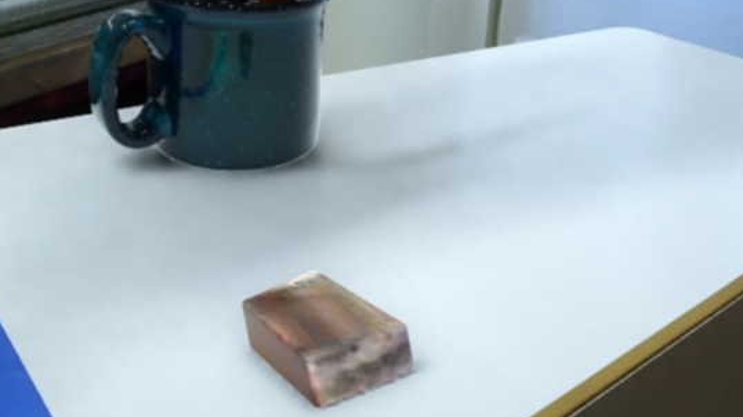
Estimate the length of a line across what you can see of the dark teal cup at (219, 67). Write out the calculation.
Actual size ≈ 12.3 cm
Edges: (89, 56), (321, 76)
Size in the image = √((321 − 89)² + (76 − 56)²) = 233 px
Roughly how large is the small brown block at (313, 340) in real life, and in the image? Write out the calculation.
Actual size ≈ 4.7 cm
Edges: (263, 360), (384, 312)
Size in the image = √((384 − 263)² + (360 − 312)²) = 130 px
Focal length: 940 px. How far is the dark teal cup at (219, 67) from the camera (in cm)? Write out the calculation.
Distance from the camera = focal length × actual size ÷ size in the image = 940 × 12.3 ÷ 233 = 49.6 cm
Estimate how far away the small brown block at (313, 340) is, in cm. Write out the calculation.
Distance from the camera = focal length × actual size ÷ size in the image = 940 × 4.7 ÷ 130 = 34.0 cm
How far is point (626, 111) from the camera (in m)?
0.620
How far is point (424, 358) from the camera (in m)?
0.350
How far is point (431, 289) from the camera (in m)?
0.397
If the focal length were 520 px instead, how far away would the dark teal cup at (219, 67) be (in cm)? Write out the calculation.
Distance from the camera = focal length × actual size ÷ size in the image = 520 × 12.3 ÷ 233 = 27.5 cm
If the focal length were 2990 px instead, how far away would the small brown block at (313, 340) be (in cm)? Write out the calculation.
Distance from the camera = focal length × actual size ÷ size in the image = 2990 × 4.7 ÷ 130 = 108.1 cm
